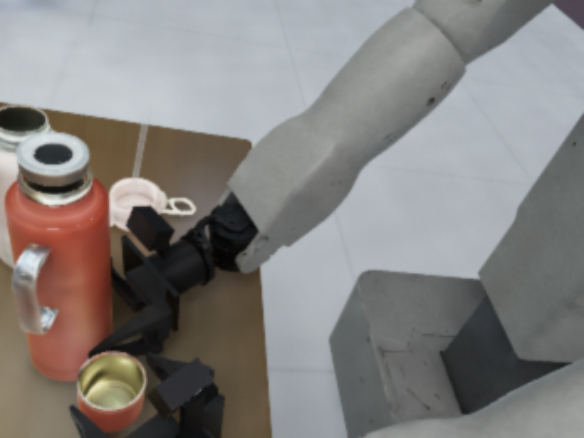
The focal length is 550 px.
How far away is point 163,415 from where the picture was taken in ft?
1.31

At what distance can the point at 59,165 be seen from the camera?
1.295 feet

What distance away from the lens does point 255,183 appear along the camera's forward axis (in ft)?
2.05

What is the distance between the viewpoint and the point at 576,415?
0.34m

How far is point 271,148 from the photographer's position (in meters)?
0.62

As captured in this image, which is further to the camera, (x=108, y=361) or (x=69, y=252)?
(x=108, y=361)

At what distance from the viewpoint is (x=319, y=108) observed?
60.6cm

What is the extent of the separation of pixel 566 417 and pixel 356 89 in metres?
0.37

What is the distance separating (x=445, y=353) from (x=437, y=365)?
0.99 inches

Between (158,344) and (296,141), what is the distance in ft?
0.87

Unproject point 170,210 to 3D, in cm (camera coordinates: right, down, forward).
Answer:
(-16.8, -1.1, 74.8)

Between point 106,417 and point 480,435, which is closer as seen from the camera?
point 480,435

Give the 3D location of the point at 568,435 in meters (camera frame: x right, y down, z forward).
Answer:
(0.168, 0.132, 0.334)

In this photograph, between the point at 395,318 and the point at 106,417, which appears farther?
the point at 395,318

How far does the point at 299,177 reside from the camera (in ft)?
1.94

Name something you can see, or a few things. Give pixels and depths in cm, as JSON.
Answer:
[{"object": "red bottle", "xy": [52, 302], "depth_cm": 45.5}, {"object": "red cup lid", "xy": [103, 395], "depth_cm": 53.4}, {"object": "pink lid", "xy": [138, 195], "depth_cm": 74.0}]

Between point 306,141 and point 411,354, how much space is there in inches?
19.97

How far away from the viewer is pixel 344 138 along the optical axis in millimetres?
591
